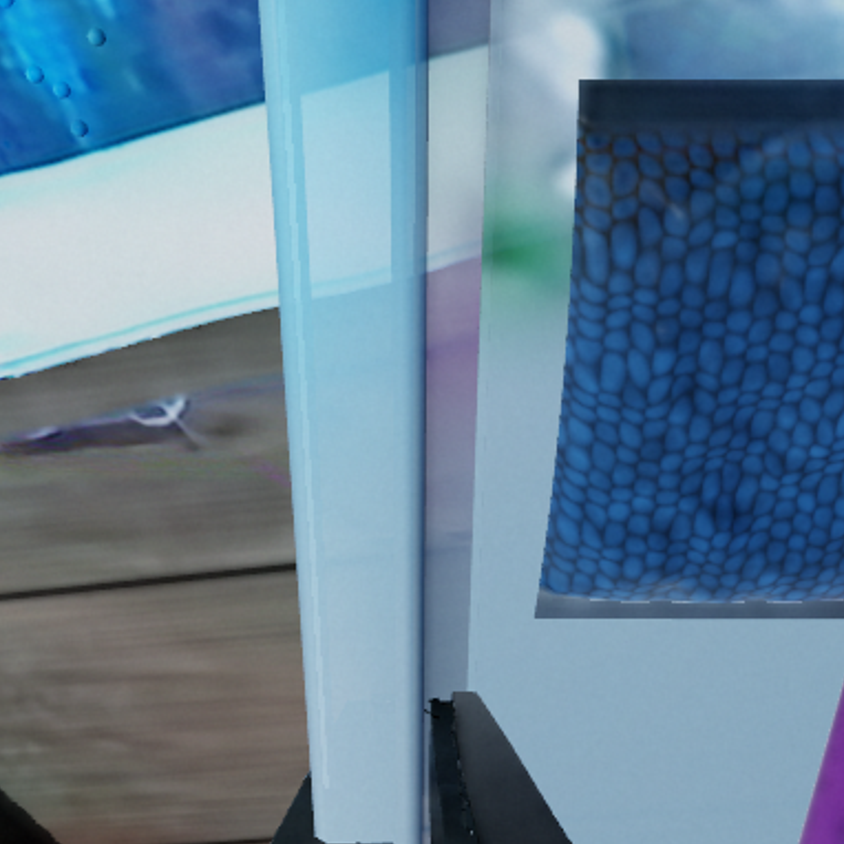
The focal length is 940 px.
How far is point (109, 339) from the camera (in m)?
0.156
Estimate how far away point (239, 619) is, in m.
0.193
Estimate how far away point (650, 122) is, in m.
0.097
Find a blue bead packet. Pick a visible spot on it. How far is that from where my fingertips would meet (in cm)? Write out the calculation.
Where the fingertips would meet: at (414, 744), depth ≈ 9.8 cm
Blue bead packet: at (736, 264), depth ≈ 9.7 cm
Ahead = object depth - fingertip depth = 9.7 - 9.8 = -0.1 cm
Right of the fingertips ≈ 3.4 cm
Down from the fingertips ≈ -5.0 cm
Total distance = √(ahead² + right² + down²) = √((-0.1)² + 3.4² + (-5.0)²) = 6.0 cm
